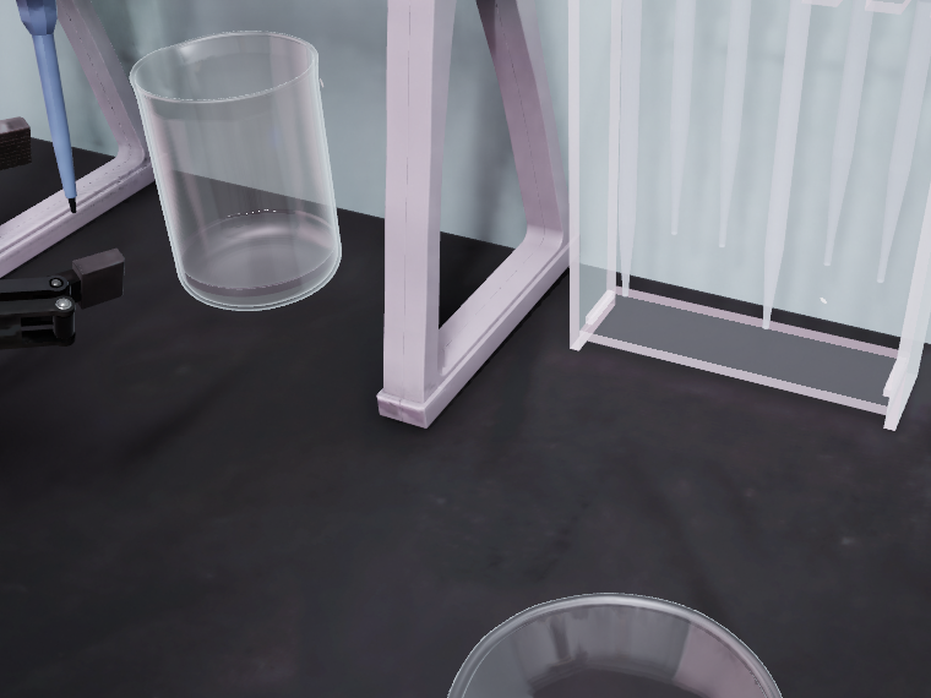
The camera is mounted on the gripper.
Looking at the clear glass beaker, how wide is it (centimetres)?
around 9cm

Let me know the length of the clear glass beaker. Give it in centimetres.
around 14cm

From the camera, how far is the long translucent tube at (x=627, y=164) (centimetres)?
around 53cm

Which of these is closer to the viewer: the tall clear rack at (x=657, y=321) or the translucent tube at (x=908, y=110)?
the translucent tube

